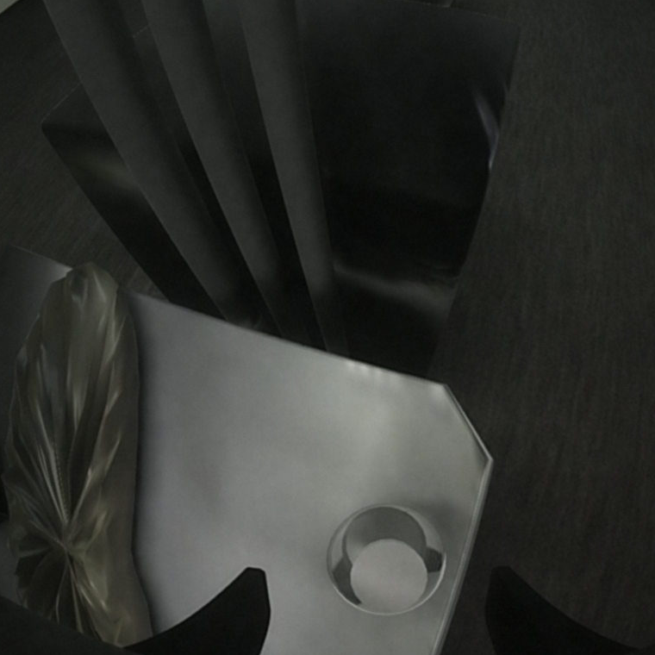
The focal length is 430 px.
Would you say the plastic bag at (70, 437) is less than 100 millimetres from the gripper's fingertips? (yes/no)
no
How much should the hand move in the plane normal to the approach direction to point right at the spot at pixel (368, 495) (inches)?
Aligning the claw with the spot at pixel (368, 495) in the gripper's frame takes 0.3 inches to the left and 2.5 inches down.
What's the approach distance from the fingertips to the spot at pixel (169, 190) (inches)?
The forward distance from the fingertips along the gripper's pointing direction to the spot at pixel (169, 190) is 6.8 inches.
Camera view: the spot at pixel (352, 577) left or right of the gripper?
With the gripper as reference, the spot at pixel (352, 577) sits to the left.
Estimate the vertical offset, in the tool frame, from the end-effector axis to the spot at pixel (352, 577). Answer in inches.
The up/down move of the end effector in its own frame that lines it up with the spot at pixel (352, 577) is 0.6 inches down.
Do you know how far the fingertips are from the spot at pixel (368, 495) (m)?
From the fingertips, the distance to the spot at pixel (368, 495) comes to 0.194 metres.
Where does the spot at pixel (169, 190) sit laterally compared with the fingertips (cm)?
The sideways correction needed to align the end effector with the spot at pixel (169, 190) is 15.2 centimetres to the left.
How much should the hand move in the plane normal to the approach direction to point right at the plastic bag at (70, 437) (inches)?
To line the gripper up with the plastic bag at (70, 437) in its own frame, it should move 9.8 inches to the left and 1.0 inches down.
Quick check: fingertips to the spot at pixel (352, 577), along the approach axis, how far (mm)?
Along where the gripper points, the separation between its tips and the spot at pixel (352, 577) is 27 millimetres.
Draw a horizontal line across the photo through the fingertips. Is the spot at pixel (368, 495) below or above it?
The spot at pixel (368, 495) appears above the fingertips in the photo.
